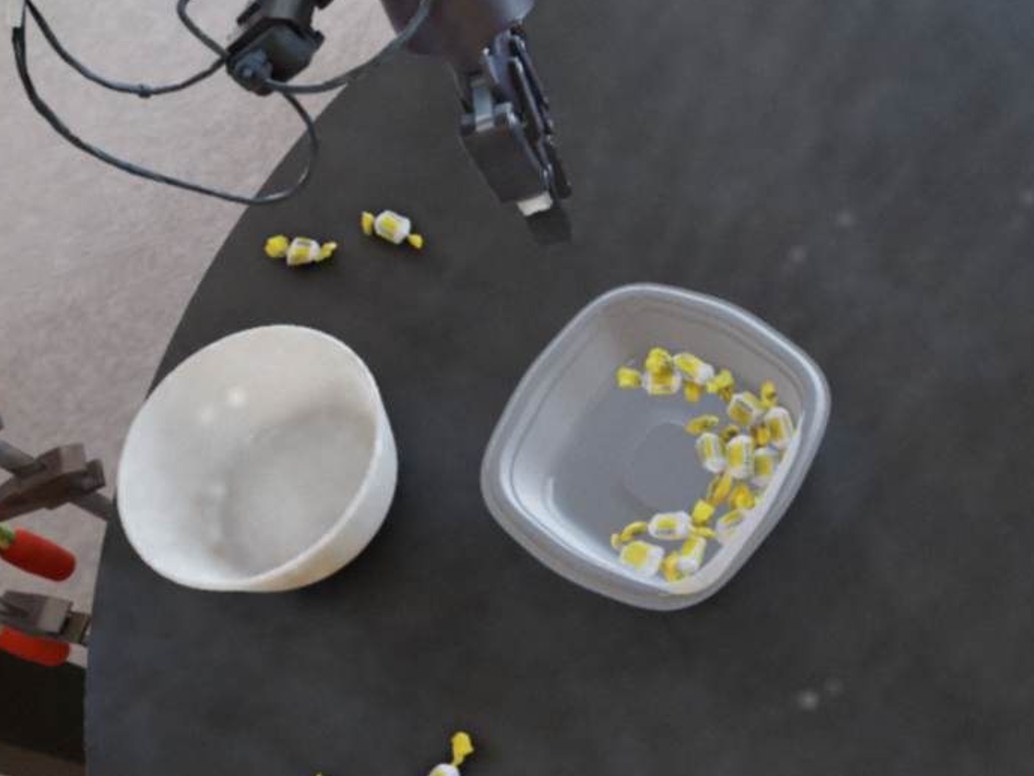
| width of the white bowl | 16.3 centimeters |
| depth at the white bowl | 82.9 centimeters |
